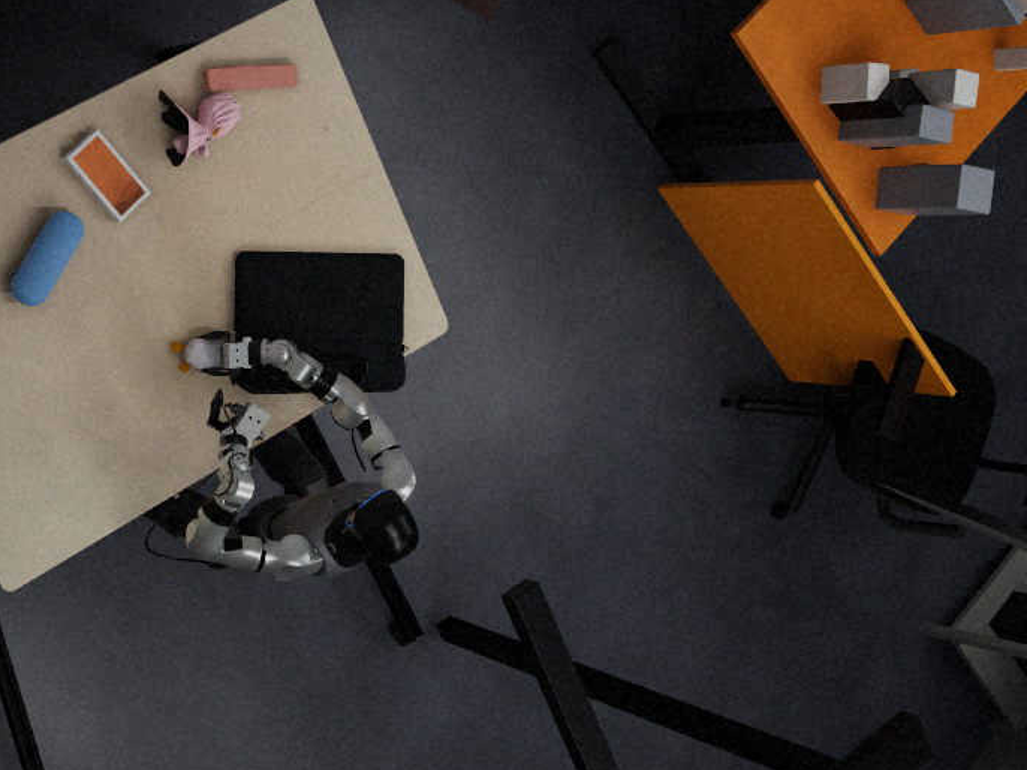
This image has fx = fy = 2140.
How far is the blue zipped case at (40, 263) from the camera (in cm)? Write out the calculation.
Actual span ≈ 20.3 cm
Edge pixels: (18, 301), (71, 213)
Span in pixels = √((71 - 18)² + (301 - 213)²) = 103 px
Depth = focal length · actual span / span in pixels = 2140 · 20.3 / 103 = 421.8 cm
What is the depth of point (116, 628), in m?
5.18
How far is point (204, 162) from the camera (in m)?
4.38
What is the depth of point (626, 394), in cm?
588.4
